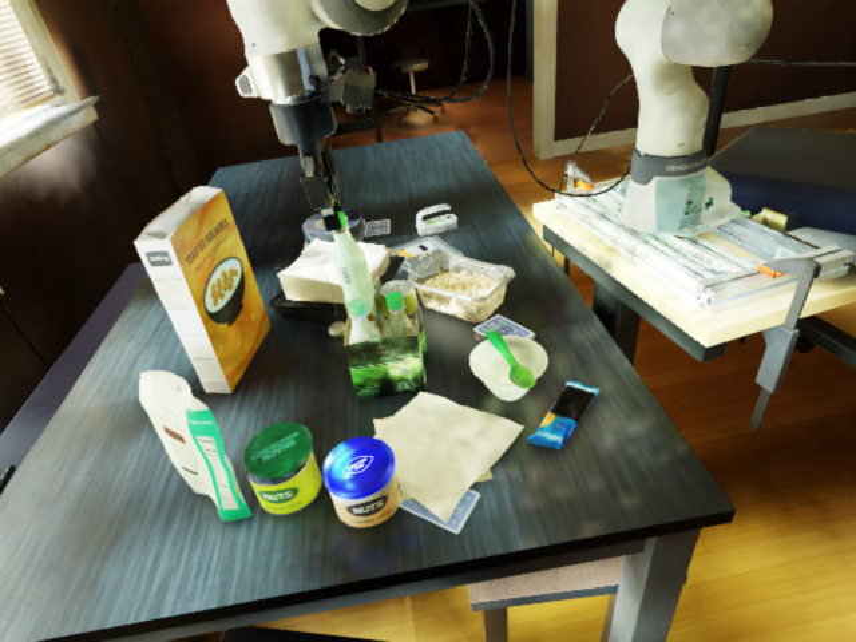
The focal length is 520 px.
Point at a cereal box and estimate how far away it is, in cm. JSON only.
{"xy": [201, 289], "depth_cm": 80.0}
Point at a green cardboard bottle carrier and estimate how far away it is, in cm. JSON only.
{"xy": [373, 365], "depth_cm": 79.2}
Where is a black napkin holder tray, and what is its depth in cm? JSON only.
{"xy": [285, 306], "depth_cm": 101.4}
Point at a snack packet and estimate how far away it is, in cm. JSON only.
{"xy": [567, 413], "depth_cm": 73.7}
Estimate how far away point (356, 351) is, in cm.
77.2
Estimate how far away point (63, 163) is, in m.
1.93
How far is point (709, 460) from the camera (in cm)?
153.0
